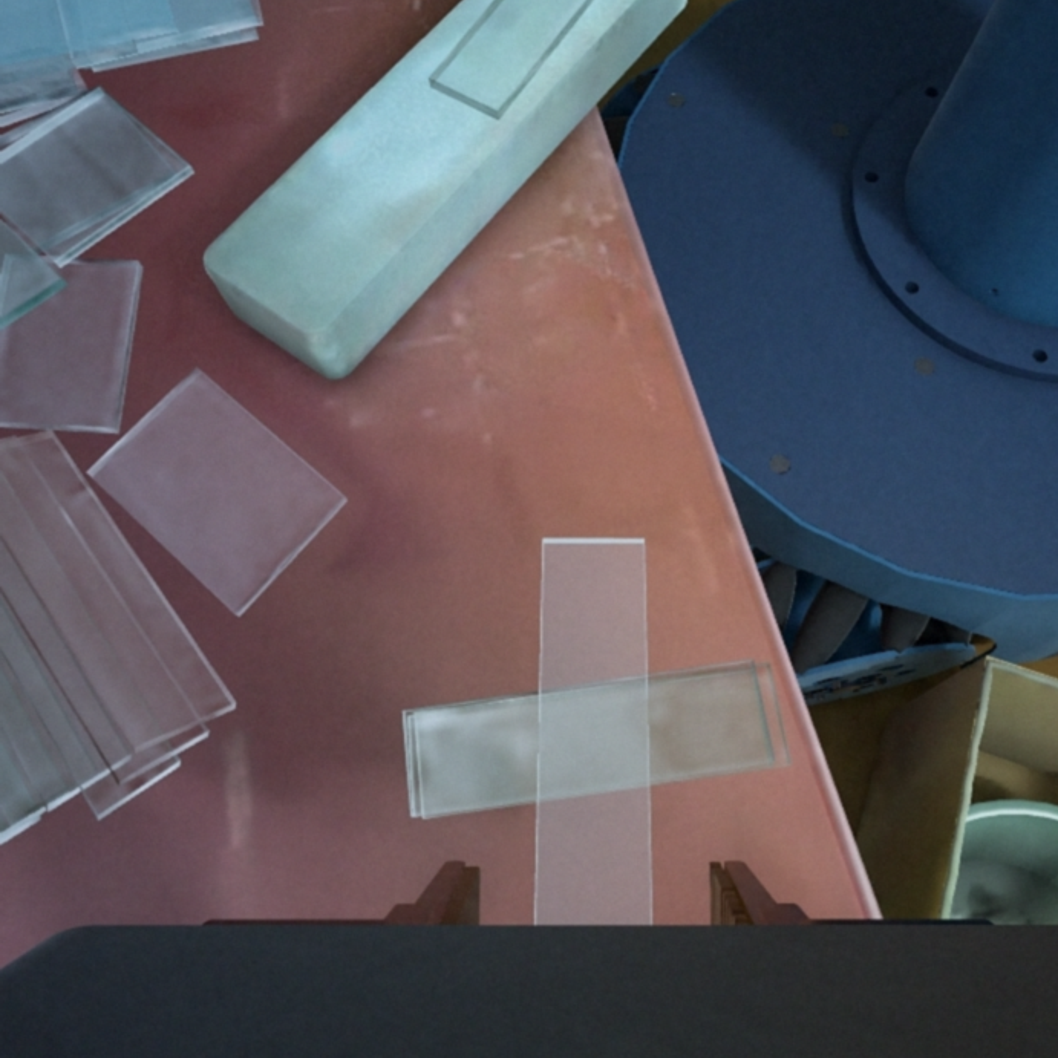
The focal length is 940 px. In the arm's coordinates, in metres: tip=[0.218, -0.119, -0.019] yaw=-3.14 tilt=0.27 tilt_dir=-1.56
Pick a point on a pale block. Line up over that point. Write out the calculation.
Pale block: pixel (383, 205)
Going straight down, the gripper lands at: (594, 895)
Gap right in the image ≈ -0.062 m
Gap up in the image ≈ 0.185 m
Image right, in the arm's axes = (cos(yaw), sin(yaw)) = (cos(-3.14), sin(-3.14)) = (-1.000, -0.002)
Image up, in the arm's axes = (-sin(yaw), cos(yaw)) = (0.002, -1.000)
Move = gap right · image right + gap up · image up = -0.062 · (-1.000, -0.002) + 0.185 · (0.002, -1.000) = (0.062, -0.185) m
New position = tip + move = (0.218, -0.119) + (0.062, -0.185) = (0.280, -0.304) m
Distance to move = √(0.062² + (-0.185)²) = 0.195 m
Lined up already (within 0.02 m)? 0.195 ≥ 0.02, so no
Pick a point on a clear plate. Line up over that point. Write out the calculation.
Clear plate: pixel (8, 69)
Going straight down, the gripper lands at: (594, 895)
Gap right in the image ≈ -0.189 m
Gap up in the image ≈ 0.244 m
Image right, in the arm's axes = (cos(yaw), sin(yaw)) = (cos(-3.14), sin(-3.14)) = (-1.000, -0.002)
Image up, in the arm's axes = (-sin(yaw), cos(yaw)) = (0.002, -1.000)
Move = gap right · image right + gap up · image up = -0.189 · (-1.000, -0.002) + 0.244 · (0.002, -1.000) = (0.189, -0.244) m
New position = tip + move = (0.218, -0.119) + (0.189, -0.244) = (0.407, -0.363) m
Distance to move = √(0.189² + (-0.244)²) = 0.309 m
Lined up already (within 0.02 m)? 0.309 ≥ 0.02, so no
